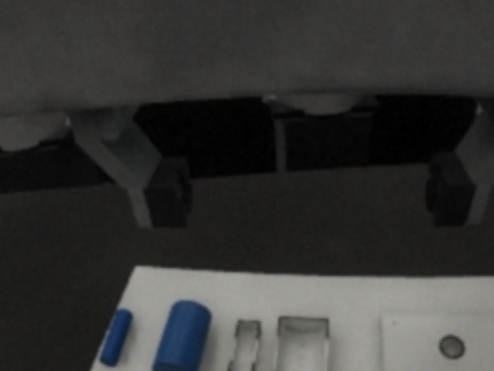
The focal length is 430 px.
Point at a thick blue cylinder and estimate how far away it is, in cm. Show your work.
Position in the image: (188, 349)
Edges: (161, 337), (205, 348)
Span in the image = √((205 - 161)² + (348 - 337)²) = 45 px
Actual span ≈ 3.3 cm
Depth = focal length · actual span / span in the image = 430 · 3.3 / 45 = 31.5 cm
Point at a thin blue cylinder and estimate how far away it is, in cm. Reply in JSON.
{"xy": [121, 331], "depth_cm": 33.0}
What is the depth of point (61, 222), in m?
0.494
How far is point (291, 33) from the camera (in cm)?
8.1
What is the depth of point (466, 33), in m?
0.072
